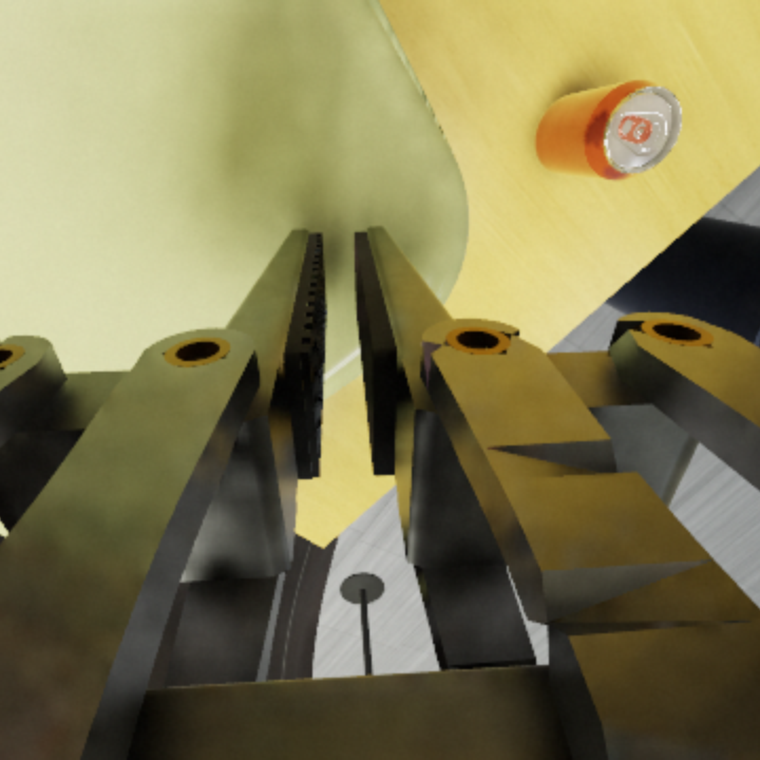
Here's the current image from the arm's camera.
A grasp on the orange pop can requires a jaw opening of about 6.7 centimetres.
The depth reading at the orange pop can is 31.5 centimetres.
